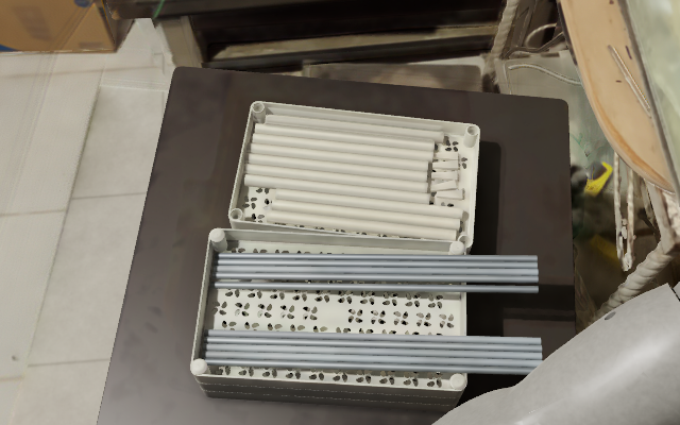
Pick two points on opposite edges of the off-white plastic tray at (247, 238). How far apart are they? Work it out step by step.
Physical size ≈ 32.1 cm
Edges: (198, 304), (466, 320)
Size in pixels = √((466 - 198)² + (320 - 304)²) = 268 px
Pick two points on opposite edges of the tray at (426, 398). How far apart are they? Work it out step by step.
Physical size ≈ 30.1 cm
Edges: (199, 385), (457, 401)
Size in pixels = √((457 - 199)² + (401 - 385)²) = 258 px
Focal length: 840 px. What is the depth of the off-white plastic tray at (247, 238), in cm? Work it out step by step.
Distance from the camera = focal length · physical size / size in pixels = 840 · 32.1 / 268 = 100.6 cm
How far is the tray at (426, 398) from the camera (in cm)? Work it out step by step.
Distance from the camera = focal length · physical size / size in pixels = 840 · 30.1 / 258 = 98.0 cm
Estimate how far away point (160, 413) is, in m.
1.025
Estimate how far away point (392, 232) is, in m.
1.077
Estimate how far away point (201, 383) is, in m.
0.971
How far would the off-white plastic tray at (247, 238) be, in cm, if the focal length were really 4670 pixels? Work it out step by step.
Distance from the camera = focal length · physical size / size in pixels = 4670 · 32.1 / 268 = 559.4 cm
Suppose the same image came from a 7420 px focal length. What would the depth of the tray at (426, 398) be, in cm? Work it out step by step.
Distance from the camera = focal length · physical size / size in pixels = 7420 · 30.1 / 258 = 865.7 cm
